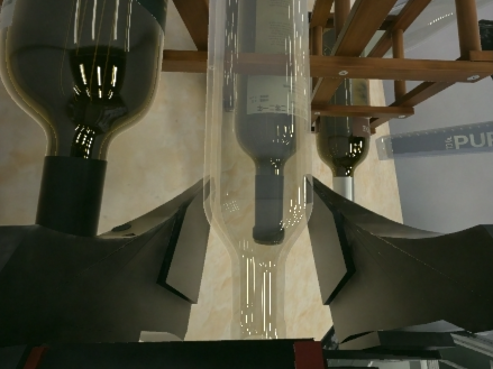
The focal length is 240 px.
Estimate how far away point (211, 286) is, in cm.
26.5
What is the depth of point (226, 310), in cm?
27.5
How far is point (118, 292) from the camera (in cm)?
5.4
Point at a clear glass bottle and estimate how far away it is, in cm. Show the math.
Location: (240, 51)
Opposite edges: (204, 145), (310, 145)
Span in the image = 310 − 204 = 106 px
True span ≈ 5.2 cm
Distance from the camera = focal length × true span ÷ span in the image = 240 × 5.2 ÷ 106 = 11.8 cm
